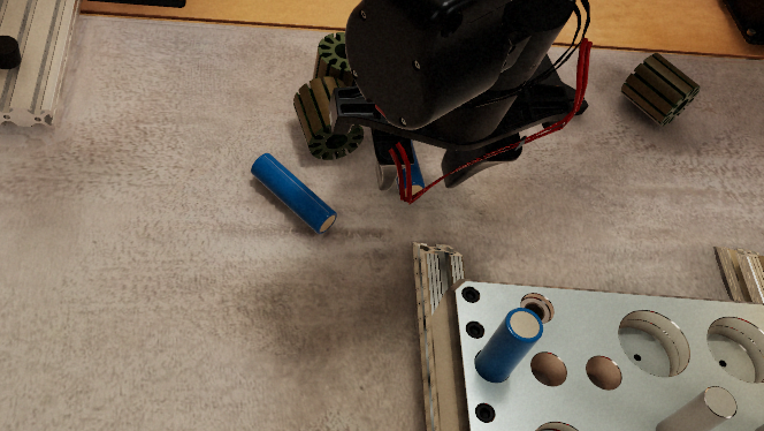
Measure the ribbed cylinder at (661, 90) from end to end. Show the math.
Physical size ≈ 5.3 cm
Opposite edges: (635, 68), (684, 109)
Size in pixels = √((684 − 635)² + (109 − 68)²) = 64 px
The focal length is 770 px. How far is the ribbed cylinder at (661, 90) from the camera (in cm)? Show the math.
Depth = focal length × physical size / size in pixels = 770 × 5.3 / 64 = 63.8 cm
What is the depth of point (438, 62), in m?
0.32
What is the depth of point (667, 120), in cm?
60.7
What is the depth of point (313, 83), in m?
0.53
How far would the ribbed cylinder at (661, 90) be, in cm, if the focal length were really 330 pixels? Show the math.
Depth = focal length × physical size / size in pixels = 330 × 5.3 / 64 = 27.3 cm
